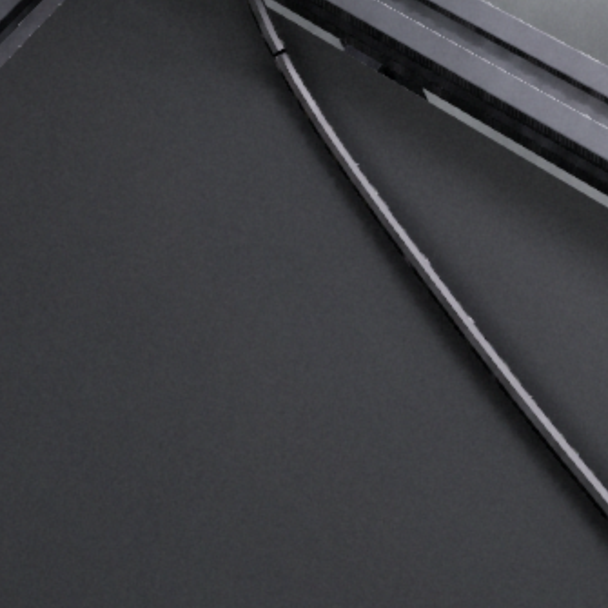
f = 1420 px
Guess how far point (55, 469) is from the lens. In metres, please. Return JSON. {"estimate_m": 0.502}
How far away does point (147, 144) sit from the point where this was shot (metres)? Return JSON. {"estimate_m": 0.549}
How much is the distance from point (443, 274) to point (449, 51) (metres)? Return JSON. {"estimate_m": 0.079}
